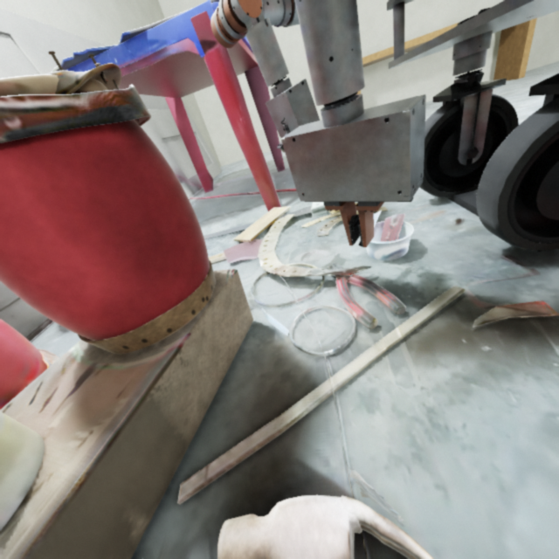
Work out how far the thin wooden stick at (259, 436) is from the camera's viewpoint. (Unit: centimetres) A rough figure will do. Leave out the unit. 24
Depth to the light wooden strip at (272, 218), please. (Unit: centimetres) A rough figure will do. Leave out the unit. 74
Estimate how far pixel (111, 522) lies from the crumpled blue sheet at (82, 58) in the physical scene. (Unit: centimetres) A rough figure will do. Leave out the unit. 97
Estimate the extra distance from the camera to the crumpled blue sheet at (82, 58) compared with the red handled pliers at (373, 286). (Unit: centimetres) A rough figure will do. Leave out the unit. 27
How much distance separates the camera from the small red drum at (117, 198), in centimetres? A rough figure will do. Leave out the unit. 19
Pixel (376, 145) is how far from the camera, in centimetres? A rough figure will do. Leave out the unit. 24
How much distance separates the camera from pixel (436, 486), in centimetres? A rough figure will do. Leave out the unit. 19
